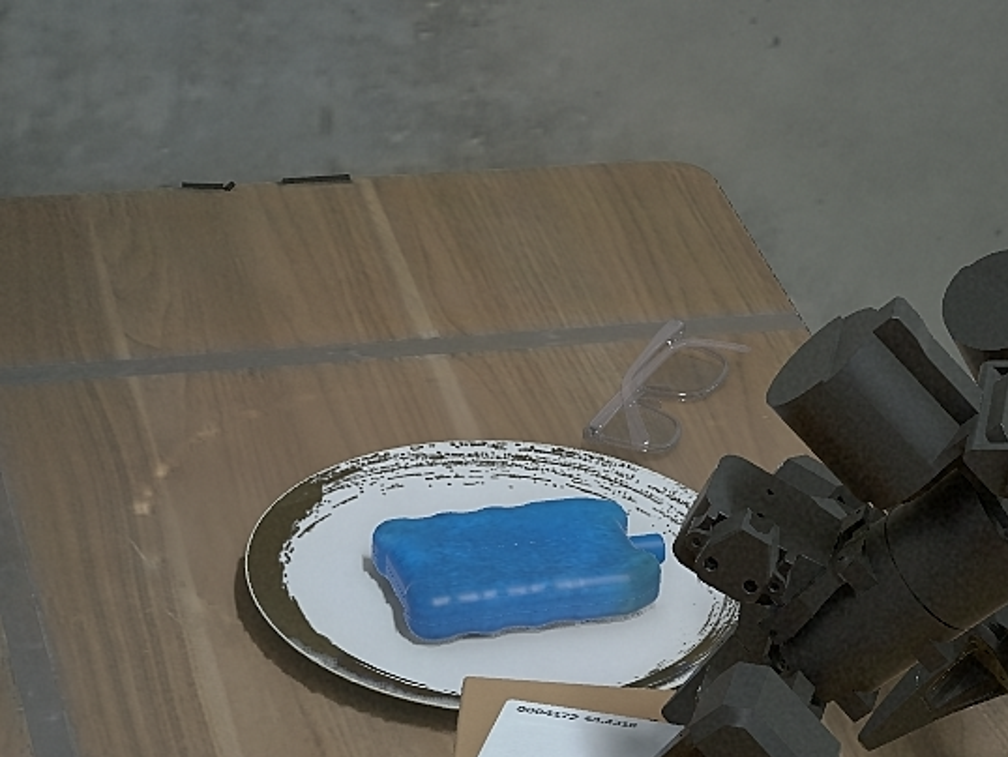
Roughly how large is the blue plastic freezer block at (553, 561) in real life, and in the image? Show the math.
True span ~ 14.3 cm
Edges: (391, 582), (664, 547)
Span in the image = sqrt((664 - 391)**2 + (582 - 547)**2) = 275 px
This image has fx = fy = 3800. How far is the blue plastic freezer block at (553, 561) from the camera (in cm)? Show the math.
Depth = focal length * true span / span in the image = 3800 * 14.3 / 275 = 197.6 cm
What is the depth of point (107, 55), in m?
2.264
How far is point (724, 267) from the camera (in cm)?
225.2
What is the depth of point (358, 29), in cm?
229.3
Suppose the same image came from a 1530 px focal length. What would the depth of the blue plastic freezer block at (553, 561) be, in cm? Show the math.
Depth = focal length * true span / span in the image = 1530 * 14.3 / 275 = 79.6 cm
